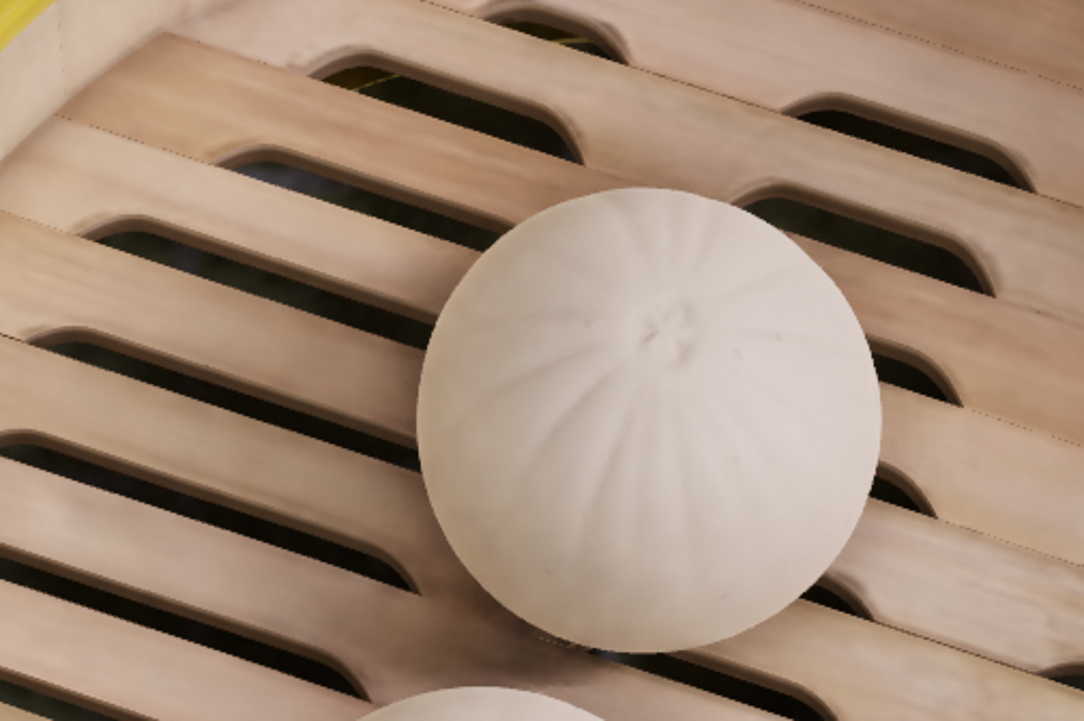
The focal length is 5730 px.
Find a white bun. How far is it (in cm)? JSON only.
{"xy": [623, 488], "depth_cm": 61.2}
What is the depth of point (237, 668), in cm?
64.0
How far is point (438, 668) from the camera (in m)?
0.640
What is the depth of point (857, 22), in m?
0.669
